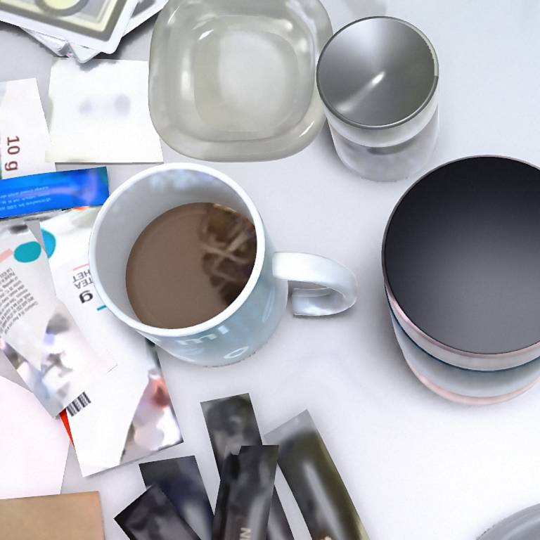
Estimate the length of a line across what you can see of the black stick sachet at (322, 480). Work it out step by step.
Real span ≈ 2.5 cm
Opposite edges: (293, 495), (339, 473)
Apparent span = √((339 - 293)² + (495 - 473)²) = 51 px
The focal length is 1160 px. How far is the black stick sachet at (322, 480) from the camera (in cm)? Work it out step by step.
Depth = focal length · real span / apparent span = 1160 · 2.5 / 51 = 56.9 cm
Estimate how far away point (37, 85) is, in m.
0.648
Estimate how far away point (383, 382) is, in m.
0.581
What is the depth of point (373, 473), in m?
0.571
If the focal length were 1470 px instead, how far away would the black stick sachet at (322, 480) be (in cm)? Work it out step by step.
Depth = focal length · real span / apparent span = 1470 · 2.5 / 51 = 72.1 cm
